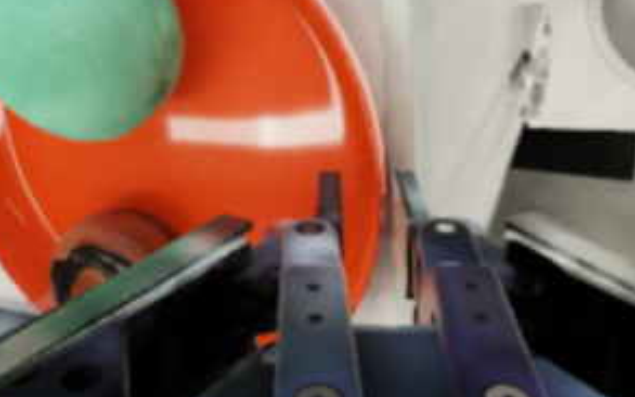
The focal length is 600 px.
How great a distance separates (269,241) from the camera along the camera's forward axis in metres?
0.141

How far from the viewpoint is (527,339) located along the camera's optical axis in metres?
0.133

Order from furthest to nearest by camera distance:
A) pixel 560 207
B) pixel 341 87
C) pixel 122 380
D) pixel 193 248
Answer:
pixel 560 207, pixel 341 87, pixel 193 248, pixel 122 380

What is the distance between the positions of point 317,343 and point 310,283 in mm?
17

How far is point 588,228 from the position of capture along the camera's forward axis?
100.1 centimetres

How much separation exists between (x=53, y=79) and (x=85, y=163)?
8.8cm

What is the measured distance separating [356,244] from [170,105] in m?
0.081

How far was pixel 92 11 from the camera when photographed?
15.3 centimetres

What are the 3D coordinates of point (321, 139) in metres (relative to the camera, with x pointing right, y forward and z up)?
(0.001, 0.194, 0.019)

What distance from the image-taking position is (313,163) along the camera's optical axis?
19.8cm

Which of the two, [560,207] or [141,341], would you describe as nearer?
[141,341]

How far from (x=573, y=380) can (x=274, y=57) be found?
0.427 feet

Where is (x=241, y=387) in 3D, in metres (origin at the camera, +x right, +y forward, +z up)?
(-0.011, 0.094, -0.028)

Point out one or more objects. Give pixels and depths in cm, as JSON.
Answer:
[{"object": "green rounded toy", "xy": [44, 27], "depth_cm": 15.0}]

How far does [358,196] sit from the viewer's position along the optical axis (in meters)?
0.196

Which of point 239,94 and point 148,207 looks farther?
point 148,207

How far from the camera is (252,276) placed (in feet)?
0.423

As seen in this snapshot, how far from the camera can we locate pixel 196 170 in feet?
0.714
